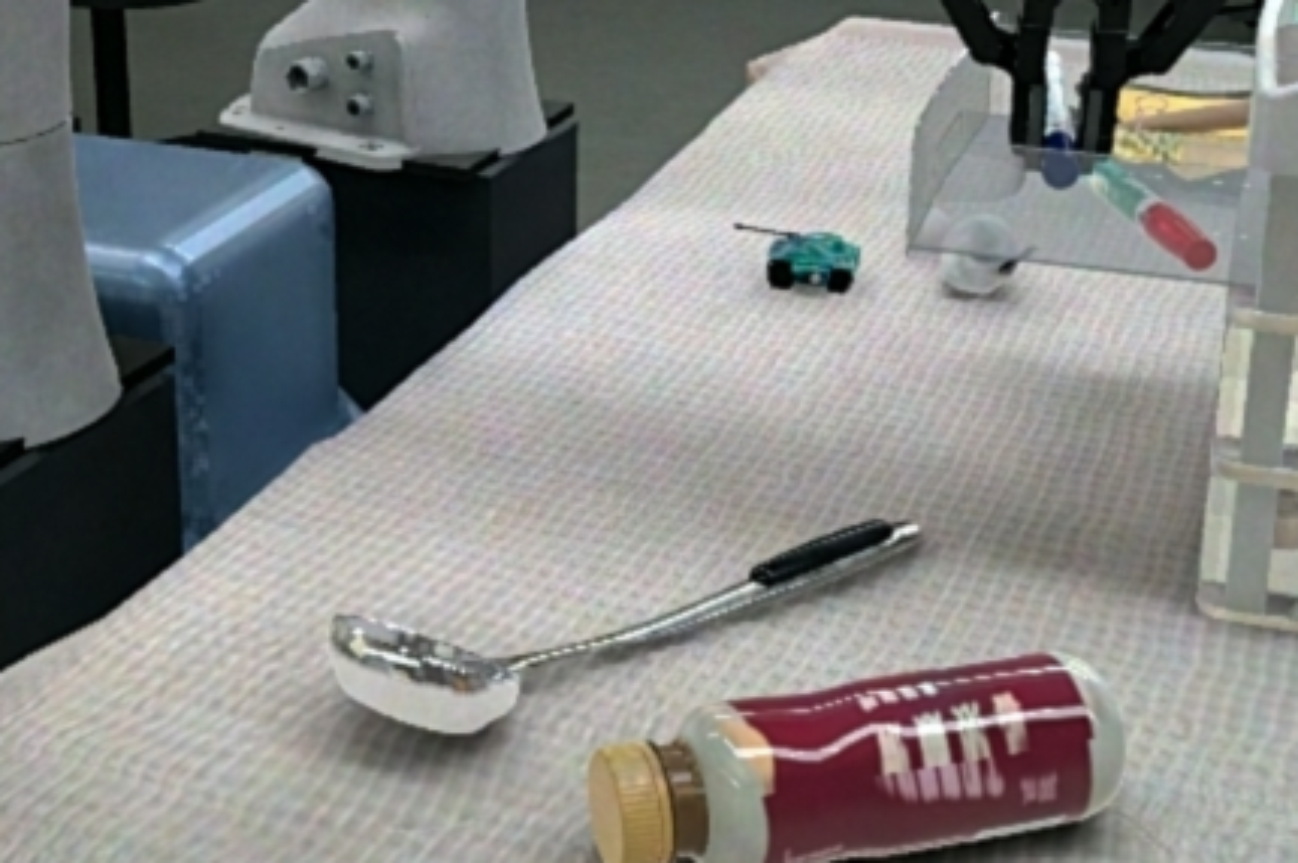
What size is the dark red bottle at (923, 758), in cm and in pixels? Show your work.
Physical size ≈ 15.0 cm
Edge pixels: (670, 801), (1122, 726)
Apparent size = √((1122 − 670)² + (801 − 726)²) = 458 px
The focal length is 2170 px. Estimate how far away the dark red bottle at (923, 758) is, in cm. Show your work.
Distance = focal length × physical size ÷ apparent size = 2170 × 15.0 ÷ 458 = 71.1 cm
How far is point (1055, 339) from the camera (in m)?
1.115
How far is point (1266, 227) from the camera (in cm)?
79.2
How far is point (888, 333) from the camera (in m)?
1.123
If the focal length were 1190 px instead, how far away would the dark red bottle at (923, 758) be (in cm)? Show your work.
Distance = focal length × physical size ÷ apparent size = 1190 × 15.0 ÷ 458 = 39.0 cm
